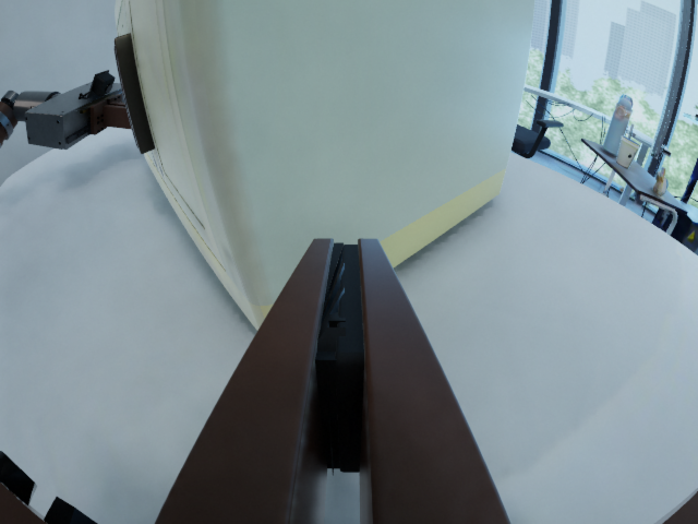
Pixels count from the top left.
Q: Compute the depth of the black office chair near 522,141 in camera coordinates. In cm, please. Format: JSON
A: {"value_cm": 121.2}
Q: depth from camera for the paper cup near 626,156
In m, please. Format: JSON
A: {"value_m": 0.661}
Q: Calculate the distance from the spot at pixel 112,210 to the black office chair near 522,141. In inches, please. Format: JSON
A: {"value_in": 61.1}
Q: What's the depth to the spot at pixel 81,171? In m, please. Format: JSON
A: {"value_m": 0.311}
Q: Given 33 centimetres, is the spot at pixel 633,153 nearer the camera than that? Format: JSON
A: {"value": false}
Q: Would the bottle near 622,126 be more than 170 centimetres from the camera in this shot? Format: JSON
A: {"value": false}
